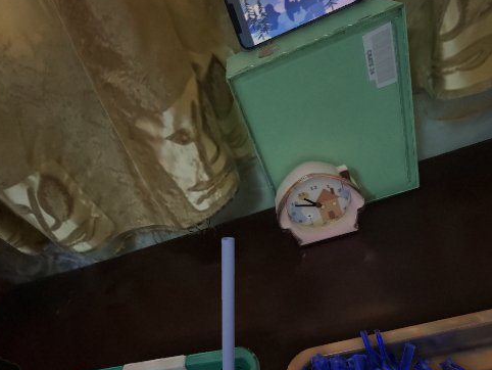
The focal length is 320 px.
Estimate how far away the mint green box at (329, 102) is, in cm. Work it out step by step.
True size ≈ 21.0 cm
Edge pixels: (237, 110), (412, 96)
Apparent size = √((412 − 237)² + (110 − 96)²) = 176 px
Distance from the camera = focal length × true size ÷ apparent size = 320 × 21.0 ÷ 176 = 38.2 cm
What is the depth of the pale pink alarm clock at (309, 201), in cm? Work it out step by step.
True size ≈ 10.8 cm
Edge pixels: (276, 211), (359, 188)
Apparent size = √((359 − 276)² + (211 − 188)²) = 86 px
Distance from the camera = focal length × true size ÷ apparent size = 320 × 10.8 ÷ 86 = 40.2 cm
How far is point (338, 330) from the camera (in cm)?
35.0
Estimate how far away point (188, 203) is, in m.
0.477
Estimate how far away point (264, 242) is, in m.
0.497
